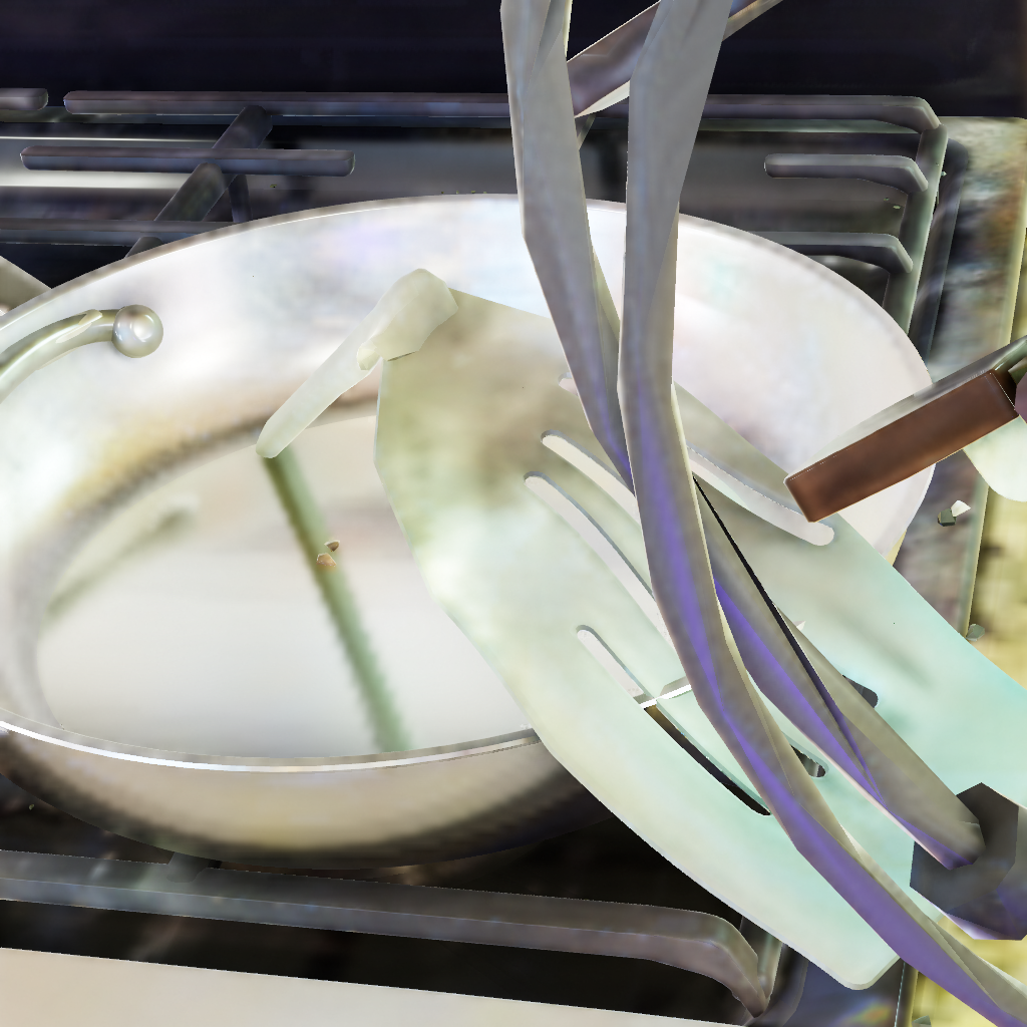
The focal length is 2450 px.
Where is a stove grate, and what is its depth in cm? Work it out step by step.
Location: (732, 959)
Endpoints: (8, 850), (776, 971)
Apparent span = √((776 - 8)² + (971 - 850)²) = 777 px
Real span ≈ 17.5 cm
Depth = focal length × real span / apparent span = 2450 × 17.5 / 777 = 55.2 cm
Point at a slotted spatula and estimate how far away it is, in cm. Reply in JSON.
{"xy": [472, 438], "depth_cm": 53.6}
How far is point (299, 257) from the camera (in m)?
0.707
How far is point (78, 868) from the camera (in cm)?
54.7
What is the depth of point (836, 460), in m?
0.339
